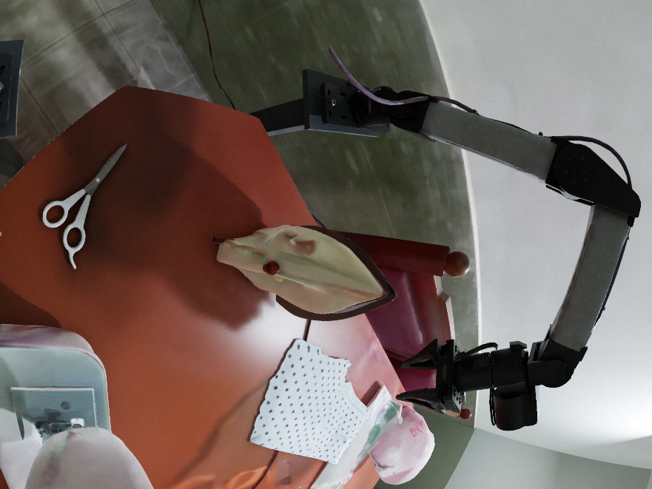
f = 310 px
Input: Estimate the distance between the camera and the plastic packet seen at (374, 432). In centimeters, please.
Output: 82.2 centimetres
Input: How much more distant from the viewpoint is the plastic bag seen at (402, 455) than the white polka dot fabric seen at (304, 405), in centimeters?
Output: 25.0 centimetres
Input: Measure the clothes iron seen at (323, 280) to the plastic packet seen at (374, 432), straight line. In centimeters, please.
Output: 78.2 centimetres
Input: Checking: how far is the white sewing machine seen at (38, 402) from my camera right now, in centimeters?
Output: 15.8 centimetres
